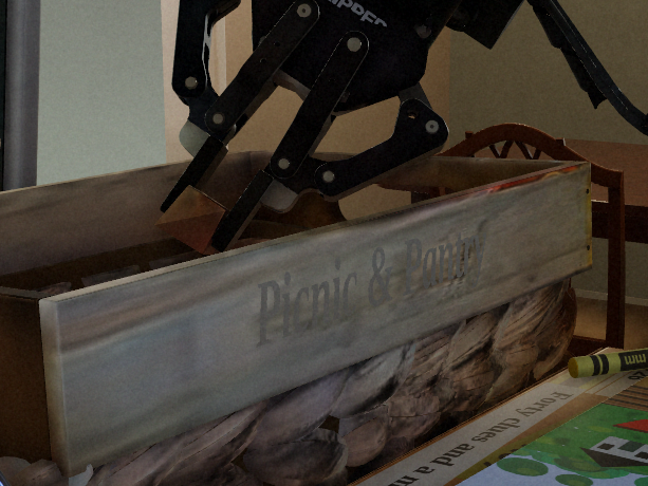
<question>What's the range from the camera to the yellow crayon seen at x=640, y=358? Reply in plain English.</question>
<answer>0.536 m or so.</answer>
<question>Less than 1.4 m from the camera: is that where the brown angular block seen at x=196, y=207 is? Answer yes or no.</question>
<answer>Yes.</answer>
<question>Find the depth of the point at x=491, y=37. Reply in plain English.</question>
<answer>Approximately 0.667 m.</answer>
